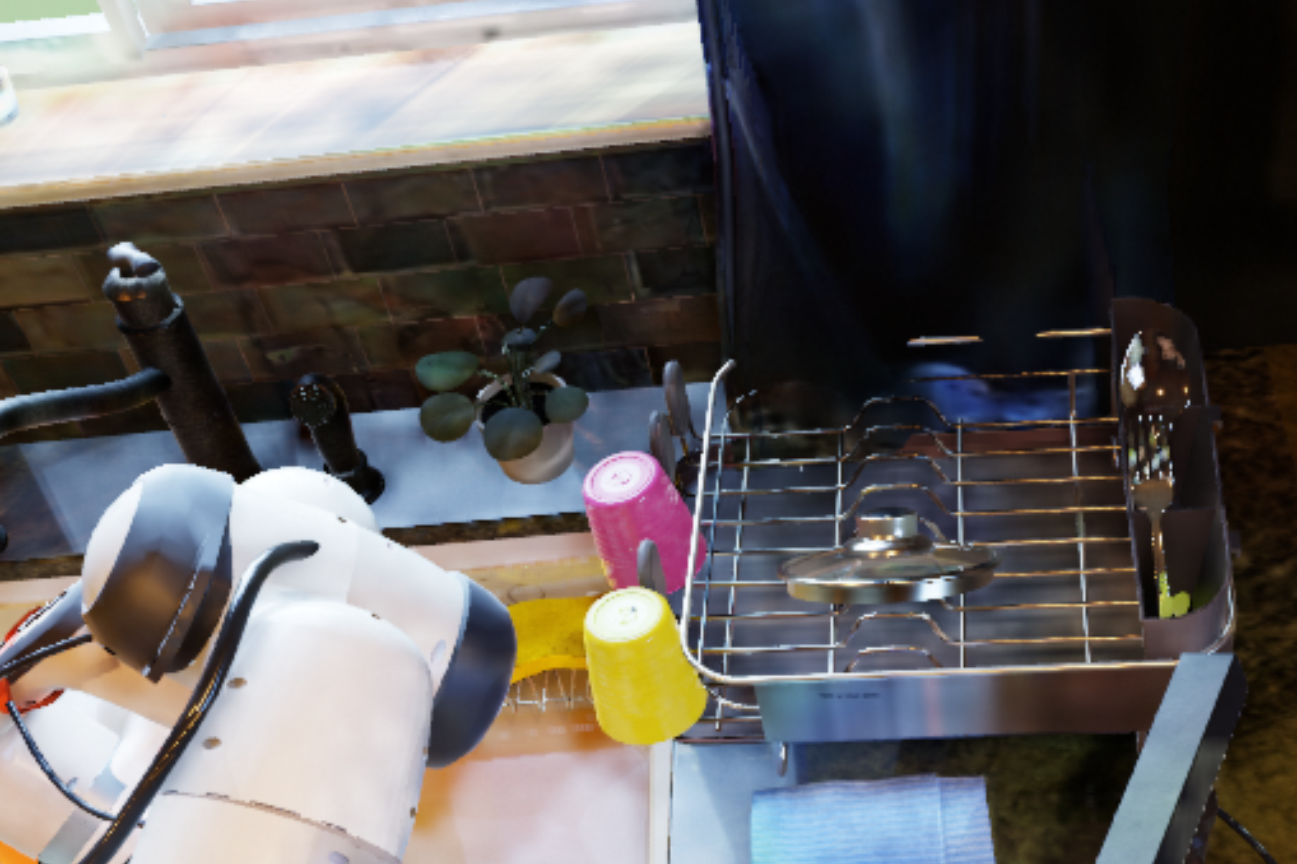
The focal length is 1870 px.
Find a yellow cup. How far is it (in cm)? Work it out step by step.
Location: (643, 671)
Endpoints: (606, 594), (666, 741)
Apparent span = sqrt((666 - 606)**2 + (741 - 594)**2) = 159 px
True span ~ 10.5 cm
Depth = focal length * true span / apparent span = 1870 * 10.5 / 159 = 123.5 cm
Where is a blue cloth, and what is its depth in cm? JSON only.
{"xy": [880, 847], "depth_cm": 123.3}
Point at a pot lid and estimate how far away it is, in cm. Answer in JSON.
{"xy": [895, 569], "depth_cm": 122.1}
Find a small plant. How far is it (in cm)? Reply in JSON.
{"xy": [533, 414], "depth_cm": 143.4}
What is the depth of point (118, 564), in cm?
87.4
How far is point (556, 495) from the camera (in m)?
1.486
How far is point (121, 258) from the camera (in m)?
1.295
